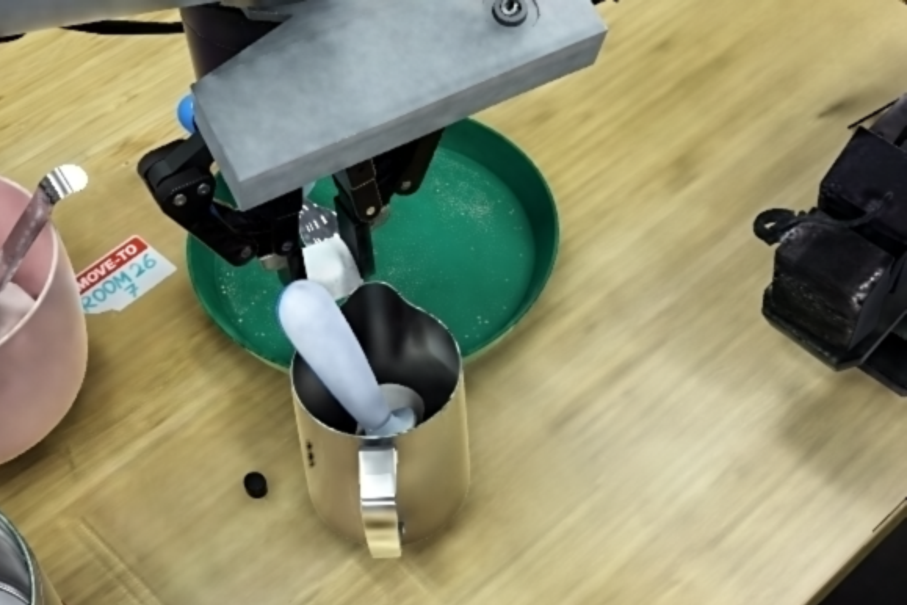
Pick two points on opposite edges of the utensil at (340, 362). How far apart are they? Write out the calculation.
Real size ≈ 2.1 cm
Endpoints: (318, 379), (361, 348)
Size in pixels = √((361 - 318)² + (379 - 348)²) = 53 px
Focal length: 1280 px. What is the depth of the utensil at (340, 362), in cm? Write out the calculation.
Distance = focal length · real size / size in pixels = 1280 · 2.1 / 53 = 50.7 cm
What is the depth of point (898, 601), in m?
1.34
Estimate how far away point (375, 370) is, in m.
0.57
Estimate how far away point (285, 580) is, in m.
0.55
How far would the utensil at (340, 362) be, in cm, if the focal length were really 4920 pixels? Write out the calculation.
Distance = focal length · real size / size in pixels = 4920 · 2.1 / 53 = 194.9 cm
